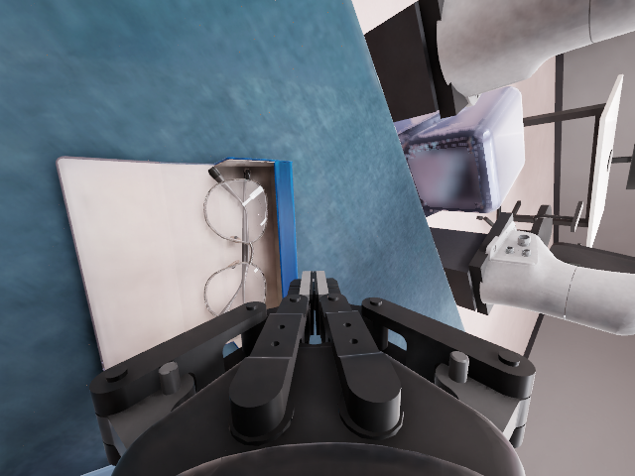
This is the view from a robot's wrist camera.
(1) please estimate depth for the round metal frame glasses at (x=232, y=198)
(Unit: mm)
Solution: The round metal frame glasses at (x=232, y=198) sits about 198 mm away.
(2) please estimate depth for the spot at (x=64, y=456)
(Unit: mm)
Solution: The spot at (x=64, y=456) sits about 171 mm away.
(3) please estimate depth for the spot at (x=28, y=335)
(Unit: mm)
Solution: The spot at (x=28, y=335) sits about 151 mm away.
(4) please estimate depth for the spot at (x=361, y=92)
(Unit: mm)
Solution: The spot at (x=361, y=92) sits about 288 mm away.
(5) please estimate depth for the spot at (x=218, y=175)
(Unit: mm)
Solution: The spot at (x=218, y=175) sits about 199 mm away.
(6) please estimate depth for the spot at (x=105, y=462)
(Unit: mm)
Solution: The spot at (x=105, y=462) sits about 186 mm away.
